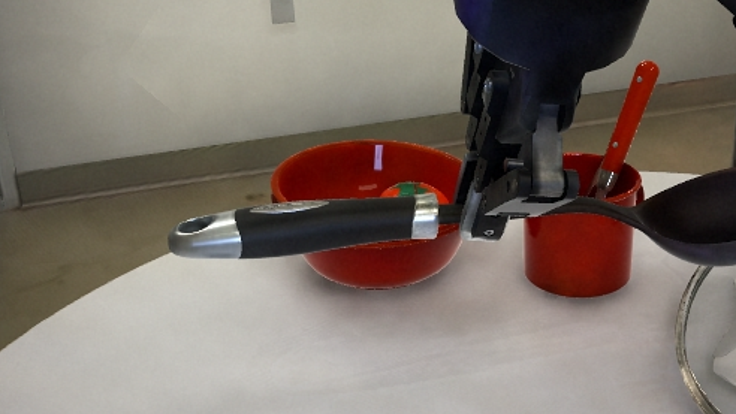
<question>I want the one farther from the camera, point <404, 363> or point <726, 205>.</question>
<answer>point <404, 363></answer>
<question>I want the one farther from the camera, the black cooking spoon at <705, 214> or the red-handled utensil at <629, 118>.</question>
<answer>red-handled utensil</answer>
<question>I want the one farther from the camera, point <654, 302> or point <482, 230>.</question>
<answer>point <654, 302></answer>
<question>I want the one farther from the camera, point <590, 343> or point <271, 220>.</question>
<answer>point <590, 343></answer>
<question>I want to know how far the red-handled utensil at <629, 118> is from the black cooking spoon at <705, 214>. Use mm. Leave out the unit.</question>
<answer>226</answer>
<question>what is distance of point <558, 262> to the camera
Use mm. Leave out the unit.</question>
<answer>744</answer>
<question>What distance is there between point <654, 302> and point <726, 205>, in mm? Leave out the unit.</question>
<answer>210</answer>
